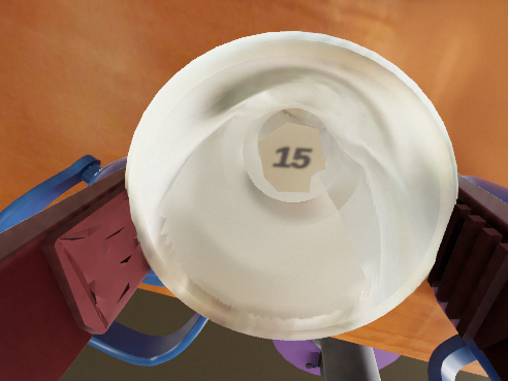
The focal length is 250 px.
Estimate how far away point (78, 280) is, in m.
0.04
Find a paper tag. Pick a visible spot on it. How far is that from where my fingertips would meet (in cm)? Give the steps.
Where the fingertips would meet: at (291, 186), depth ≈ 7.8 cm
Paper tag: at (295, 154), depth ≈ 11.2 cm
Ahead = object depth - fingertip depth = 11.2 - 7.8 = 3.4 cm
Right of the fingertips ≈ 0.2 cm
Down from the fingertips ≈ -1.6 cm
Total distance = sqrt(ahead^2 + right^2 + down^2) = sqrt(3.4^2 + 0.2^2 + (-1.6)^2) = 3.8 cm
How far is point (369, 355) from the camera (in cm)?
79.0
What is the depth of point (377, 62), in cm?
4.1
